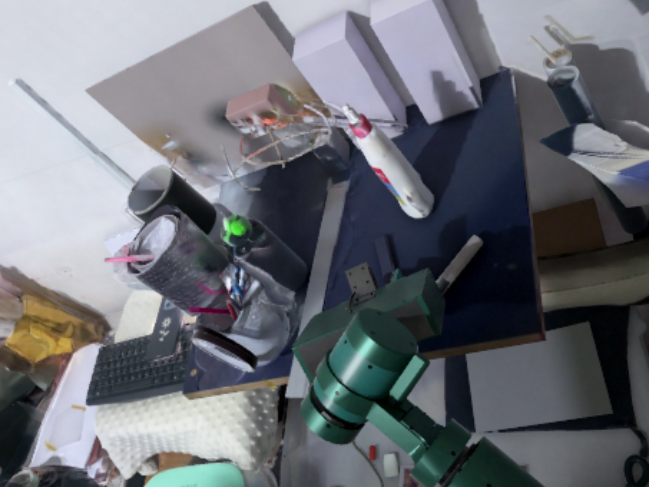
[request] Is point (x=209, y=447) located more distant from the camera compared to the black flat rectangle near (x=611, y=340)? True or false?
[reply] True
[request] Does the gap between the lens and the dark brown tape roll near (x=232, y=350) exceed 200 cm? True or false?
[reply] False
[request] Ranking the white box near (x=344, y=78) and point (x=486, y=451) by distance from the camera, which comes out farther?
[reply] white box near (x=344, y=78)
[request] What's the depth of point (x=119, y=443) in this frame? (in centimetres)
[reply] 122.1
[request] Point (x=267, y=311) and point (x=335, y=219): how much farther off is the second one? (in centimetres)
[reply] 13.6
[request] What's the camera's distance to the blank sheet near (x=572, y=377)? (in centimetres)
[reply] 93.9
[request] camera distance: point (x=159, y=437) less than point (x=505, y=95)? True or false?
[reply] False
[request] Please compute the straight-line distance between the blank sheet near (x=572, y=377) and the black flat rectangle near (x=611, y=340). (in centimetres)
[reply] 8.5
